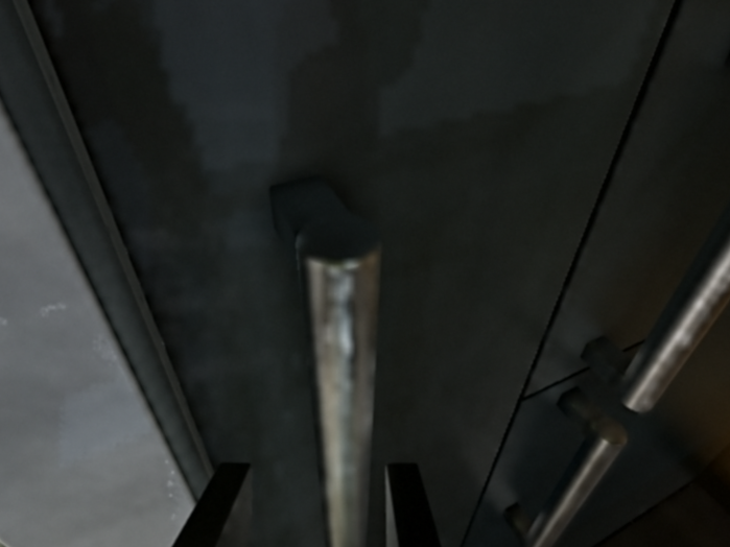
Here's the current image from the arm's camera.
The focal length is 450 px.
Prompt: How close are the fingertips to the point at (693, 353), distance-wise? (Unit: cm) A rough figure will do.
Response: 35 cm

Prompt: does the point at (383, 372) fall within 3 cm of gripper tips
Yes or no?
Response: no

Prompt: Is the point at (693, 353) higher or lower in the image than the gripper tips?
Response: higher

